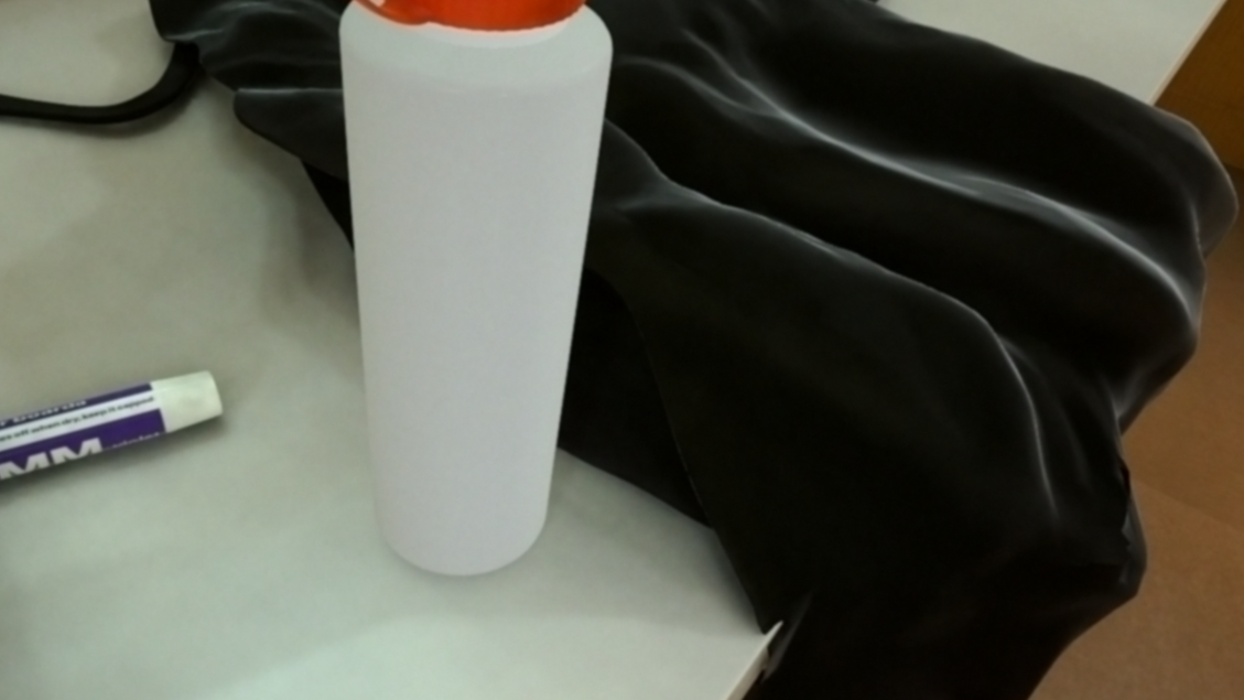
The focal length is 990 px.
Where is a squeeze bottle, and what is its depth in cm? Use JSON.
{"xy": [442, 292], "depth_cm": 21.3}
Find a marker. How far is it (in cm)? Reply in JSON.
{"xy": [46, 445], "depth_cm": 29.3}
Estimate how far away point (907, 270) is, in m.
0.36
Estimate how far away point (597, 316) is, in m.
0.33
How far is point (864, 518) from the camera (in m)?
0.30
